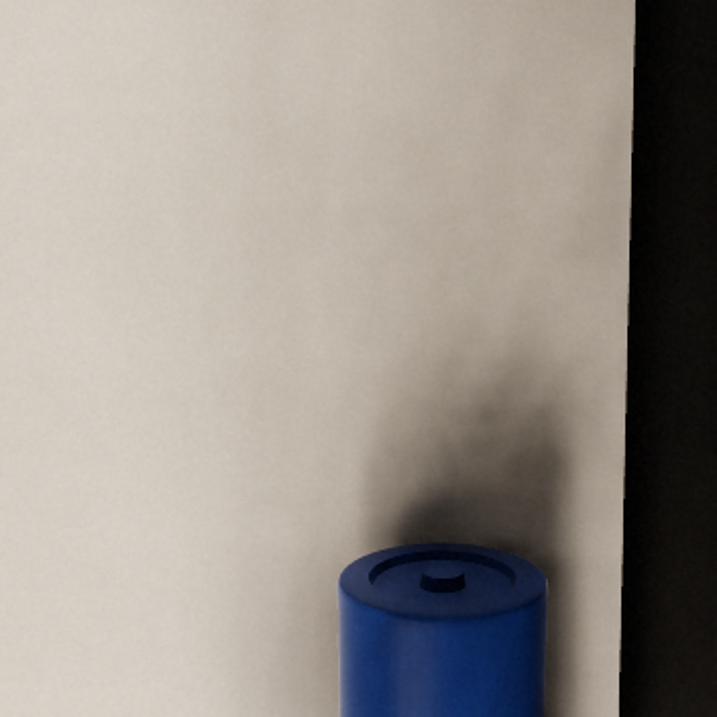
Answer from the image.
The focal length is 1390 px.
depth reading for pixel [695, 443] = 0.106m
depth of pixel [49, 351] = 0.100m
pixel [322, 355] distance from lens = 0.099m
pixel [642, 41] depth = 0.100m
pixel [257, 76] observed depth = 0.095m
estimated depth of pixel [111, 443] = 0.101m
